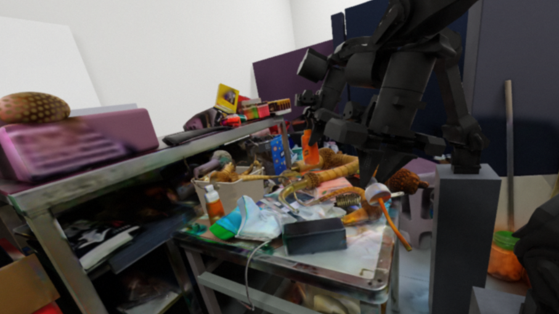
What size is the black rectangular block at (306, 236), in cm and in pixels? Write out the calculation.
Actual span ≈ 12.9 cm
Edges: (282, 240), (345, 232)
Span in the image = √((345 - 282)² + (240 - 232)²) = 64 px
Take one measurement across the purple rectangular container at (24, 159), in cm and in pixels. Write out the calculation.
Actual span ≈ 11.8 cm
Edges: (67, 117), (74, 172)
Span in the image = √((74 - 67)² + (172 - 117)²) = 55 px
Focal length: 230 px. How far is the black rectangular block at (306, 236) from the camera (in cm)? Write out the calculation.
Depth = focal length × actual span / span in the image = 230 × 12.9 / 64 = 46.4 cm
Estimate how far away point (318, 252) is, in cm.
47.3
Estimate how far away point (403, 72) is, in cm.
30.3
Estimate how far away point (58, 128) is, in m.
0.471
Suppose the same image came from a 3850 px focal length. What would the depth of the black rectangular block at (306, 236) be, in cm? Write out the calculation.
Depth = focal length × actual span / span in the image = 3850 × 12.9 / 64 = 776.0 cm
